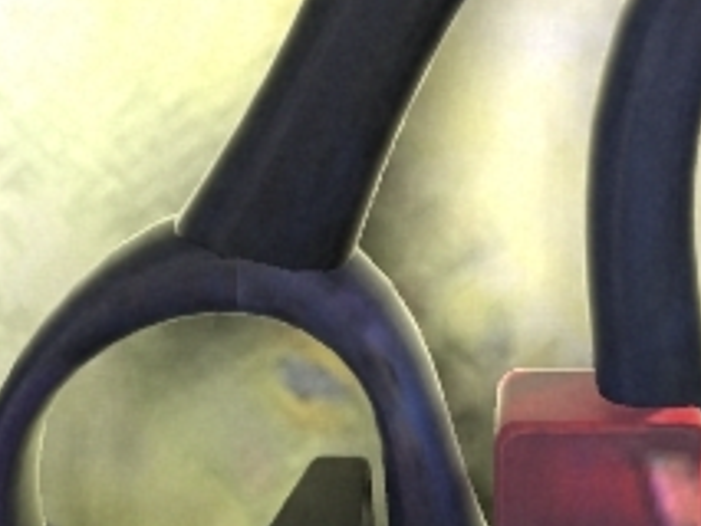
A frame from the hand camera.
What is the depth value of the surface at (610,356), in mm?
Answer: approximately 122 millimeters
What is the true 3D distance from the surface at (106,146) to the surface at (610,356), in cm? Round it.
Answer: approximately 4 centimeters
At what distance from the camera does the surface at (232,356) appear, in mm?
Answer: approximately 143 millimeters
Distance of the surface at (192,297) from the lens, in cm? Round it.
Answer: approximately 12 centimeters
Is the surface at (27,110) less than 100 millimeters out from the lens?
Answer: nope
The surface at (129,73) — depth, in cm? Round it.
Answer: approximately 14 centimeters
